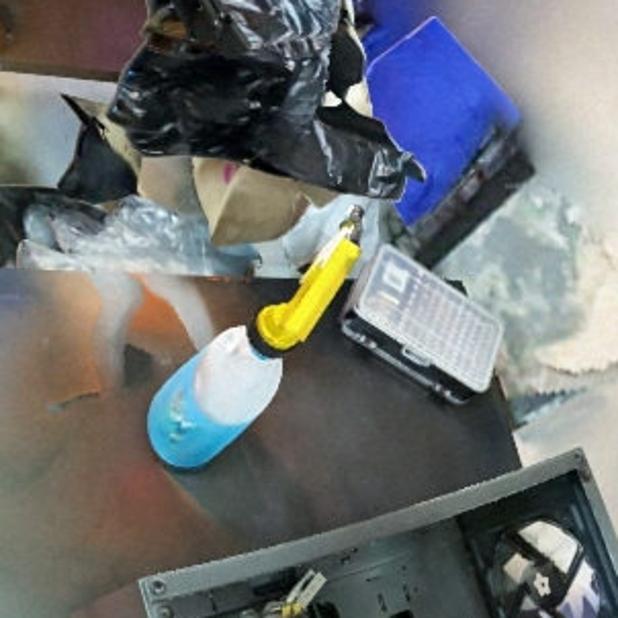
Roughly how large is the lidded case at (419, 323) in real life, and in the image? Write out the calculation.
Actual size ~ 16.3 cm
Opposite edges: (354, 280), (493, 372)
Apparent size = sqrt((493 - 354)**2 + (372 - 280)**2) = 167 px
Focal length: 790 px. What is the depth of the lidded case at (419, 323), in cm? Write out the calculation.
Depth = focal length * actual size / apparent size = 790 * 16.3 / 167 = 77.1 cm
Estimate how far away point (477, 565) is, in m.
0.61
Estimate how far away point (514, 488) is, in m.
0.47
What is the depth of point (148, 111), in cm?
67.5
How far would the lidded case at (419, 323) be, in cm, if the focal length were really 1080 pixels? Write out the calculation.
Depth = focal length * actual size / apparent size = 1080 * 16.3 / 167 = 105.4 cm
